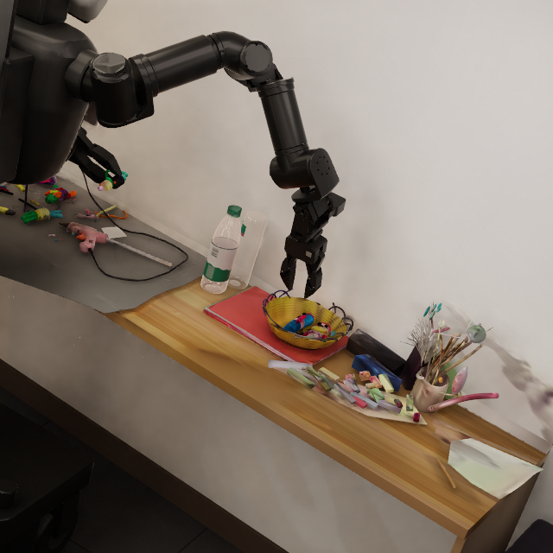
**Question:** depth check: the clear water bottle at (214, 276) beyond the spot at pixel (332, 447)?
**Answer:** yes

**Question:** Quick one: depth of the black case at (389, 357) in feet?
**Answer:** The black case at (389, 357) sits about 9.3 feet away.

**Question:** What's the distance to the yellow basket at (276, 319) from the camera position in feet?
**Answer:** The depth is 9.6 feet.

